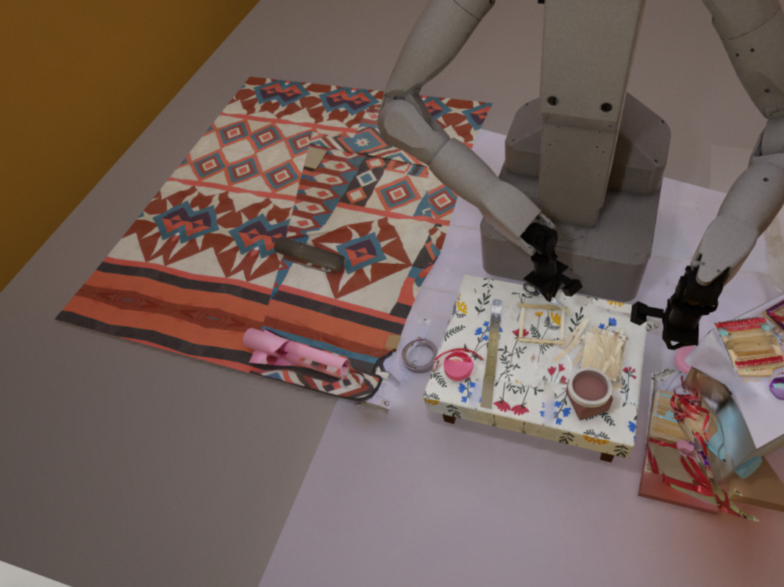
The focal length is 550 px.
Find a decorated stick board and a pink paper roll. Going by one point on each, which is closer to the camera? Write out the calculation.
Decorated stick board: pixel (740, 343), depth: about 132.7 cm
Pink paper roll: pixel (323, 362), depth: about 163.1 cm
Compare the depths: 132.7 < 163.1
Closer to the camera: decorated stick board
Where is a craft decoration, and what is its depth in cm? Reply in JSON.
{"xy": [704, 428], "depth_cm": 137.7}
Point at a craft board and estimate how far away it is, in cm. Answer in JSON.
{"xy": [688, 474], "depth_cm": 141.7}
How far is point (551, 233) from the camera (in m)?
1.318
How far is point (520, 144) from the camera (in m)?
1.677
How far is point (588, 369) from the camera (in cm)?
130.4
